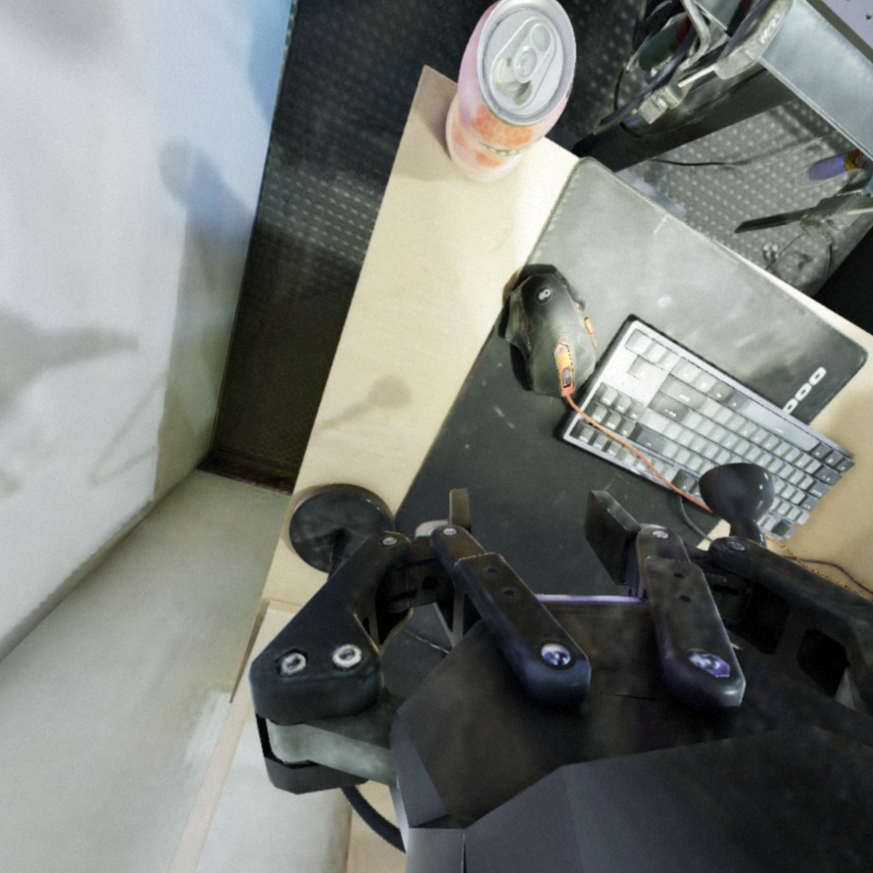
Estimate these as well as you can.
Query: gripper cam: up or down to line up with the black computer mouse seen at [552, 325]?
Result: Up
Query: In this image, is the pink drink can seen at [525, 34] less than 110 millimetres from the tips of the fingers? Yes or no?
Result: No
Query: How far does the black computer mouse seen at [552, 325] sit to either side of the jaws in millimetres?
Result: Right: 56 millimetres
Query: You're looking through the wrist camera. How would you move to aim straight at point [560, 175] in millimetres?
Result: Right: 58 millimetres, then up: 204 millimetres
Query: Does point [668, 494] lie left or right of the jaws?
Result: Right
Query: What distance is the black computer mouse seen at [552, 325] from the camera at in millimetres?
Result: Approximately 344 millimetres
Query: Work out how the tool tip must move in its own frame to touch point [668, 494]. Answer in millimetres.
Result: Right: 243 millimetres, then down: 117 millimetres, then forward: 310 millimetres
